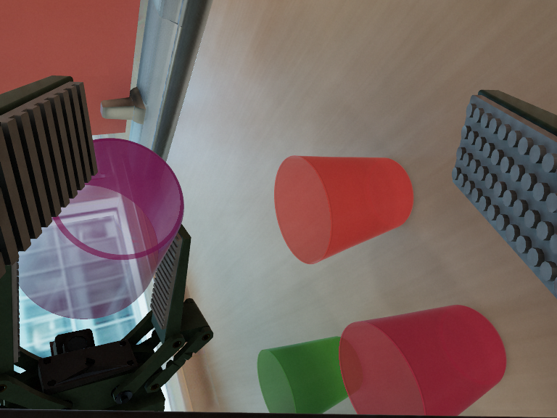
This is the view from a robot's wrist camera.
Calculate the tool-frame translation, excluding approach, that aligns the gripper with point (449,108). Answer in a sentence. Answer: The sideways and vertical offset from the gripper's axis to point (449,108) is 4.4 in to the right and 1.6 in down.
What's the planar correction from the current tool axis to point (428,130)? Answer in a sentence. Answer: You'd move 4.1 in to the right and 2.3 in down.
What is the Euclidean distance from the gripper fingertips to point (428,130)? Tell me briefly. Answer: My estimate: 8.4 in.
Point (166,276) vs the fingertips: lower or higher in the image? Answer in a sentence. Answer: Point (166,276) is lower in the image.
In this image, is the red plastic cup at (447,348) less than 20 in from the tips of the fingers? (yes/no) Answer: yes
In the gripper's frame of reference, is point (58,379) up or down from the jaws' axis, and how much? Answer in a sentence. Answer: The up/down move of the end effector in its own frame that lines it up with point (58,379) is 6.7 in down.
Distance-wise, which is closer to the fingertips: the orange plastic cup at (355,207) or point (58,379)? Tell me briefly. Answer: The orange plastic cup at (355,207).
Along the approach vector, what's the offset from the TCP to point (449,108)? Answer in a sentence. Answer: Point (449,108) is 6.5 in ahead.
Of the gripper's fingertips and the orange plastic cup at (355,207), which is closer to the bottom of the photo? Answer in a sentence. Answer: The orange plastic cup at (355,207) is nearer the bottom of the photo than the gripper's fingertips.
